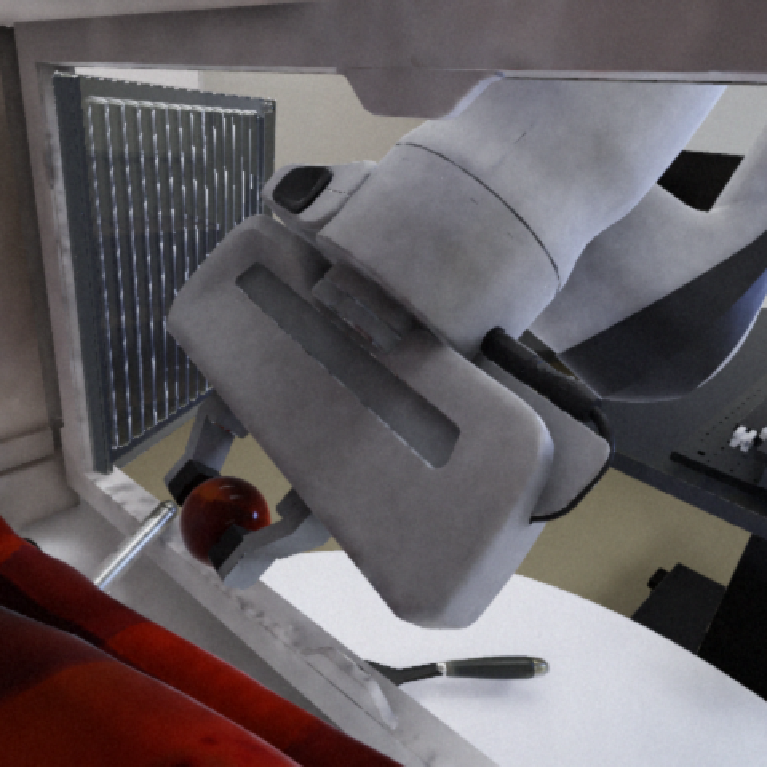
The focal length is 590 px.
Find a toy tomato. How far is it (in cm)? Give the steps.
Pixel: (202, 529)
Edge pixels: (182, 544), (256, 487)
Apparent size = sqrt((256 - 182)**2 + (544 - 487)**2) = 93 px
True size ~ 3.7 cm
Distance from the camera = focal length * true size / apparent size = 590 * 3.7 / 93 = 23.5 cm
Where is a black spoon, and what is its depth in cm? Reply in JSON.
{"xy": [513, 665], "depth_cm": 57.7}
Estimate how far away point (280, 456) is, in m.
0.22
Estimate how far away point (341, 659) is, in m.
0.22
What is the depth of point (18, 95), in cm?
28.3
